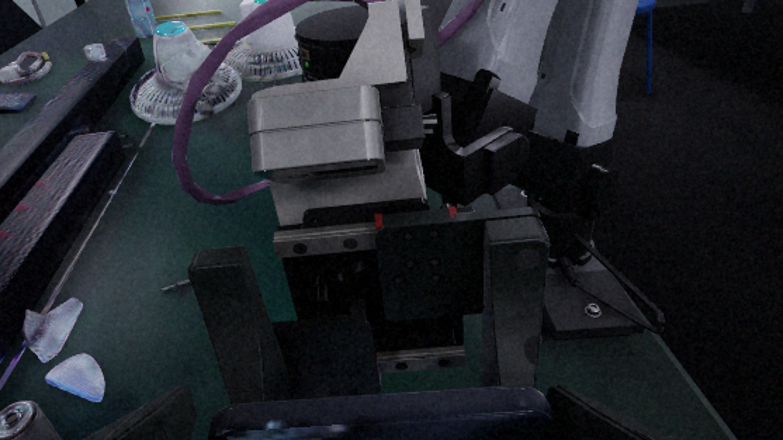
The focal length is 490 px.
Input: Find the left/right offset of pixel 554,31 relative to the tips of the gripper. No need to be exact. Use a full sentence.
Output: The side offset from the fingertips to pixel 554,31 works out to 15 centimeters to the right.
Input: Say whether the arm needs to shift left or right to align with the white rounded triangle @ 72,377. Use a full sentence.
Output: The lateral correction needed for the white rounded triangle @ 72,377 is to the left.
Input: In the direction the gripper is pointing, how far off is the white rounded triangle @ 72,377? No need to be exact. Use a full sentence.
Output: In the gripper's forward direction, the gap from the tips to the white rounded triangle @ 72,377 measures 21 centimeters.
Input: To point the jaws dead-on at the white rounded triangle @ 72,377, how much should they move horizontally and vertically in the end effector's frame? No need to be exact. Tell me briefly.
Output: Move 26 centimeters to the left and 29 centimeters down.
